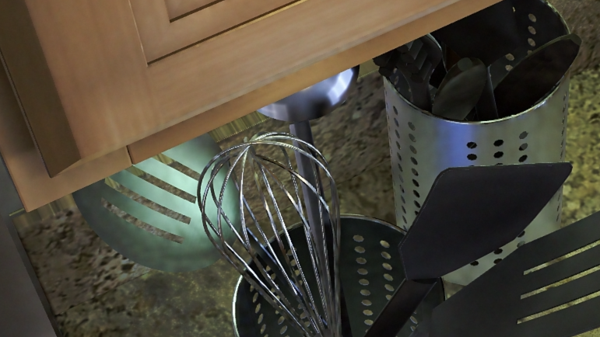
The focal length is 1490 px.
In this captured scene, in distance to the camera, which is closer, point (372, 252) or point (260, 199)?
point (372, 252)

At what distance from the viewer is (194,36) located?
0.44m

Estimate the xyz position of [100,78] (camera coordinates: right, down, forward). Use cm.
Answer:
(-5.8, -2.6, 43.4)

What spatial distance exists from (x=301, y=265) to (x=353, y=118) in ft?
0.61

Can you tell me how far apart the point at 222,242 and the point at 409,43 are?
14.0 centimetres

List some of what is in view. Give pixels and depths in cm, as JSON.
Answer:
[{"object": "black spatula", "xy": [495, 210], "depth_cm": 74.4}, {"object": "slotted turner", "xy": [495, 290], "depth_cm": 75.2}, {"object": "slotted utensil", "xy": [176, 258], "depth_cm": 78.4}, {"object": "black kitchen utensil", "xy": [467, 94], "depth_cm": 88.4}]

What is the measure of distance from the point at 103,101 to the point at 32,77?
0.03 m

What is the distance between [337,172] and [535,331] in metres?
0.36

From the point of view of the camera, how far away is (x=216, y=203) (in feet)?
2.59

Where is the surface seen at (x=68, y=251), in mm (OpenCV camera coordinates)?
(-153, 55, 989)

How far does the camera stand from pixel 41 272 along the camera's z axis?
0.99m

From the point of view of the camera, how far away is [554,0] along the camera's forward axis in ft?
3.40

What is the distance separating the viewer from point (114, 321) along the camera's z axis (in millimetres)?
1025

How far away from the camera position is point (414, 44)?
0.78 metres

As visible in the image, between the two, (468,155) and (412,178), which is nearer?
(412,178)

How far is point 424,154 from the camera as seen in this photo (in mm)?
913

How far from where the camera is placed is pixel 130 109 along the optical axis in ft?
1.47

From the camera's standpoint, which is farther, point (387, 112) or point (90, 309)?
point (90, 309)
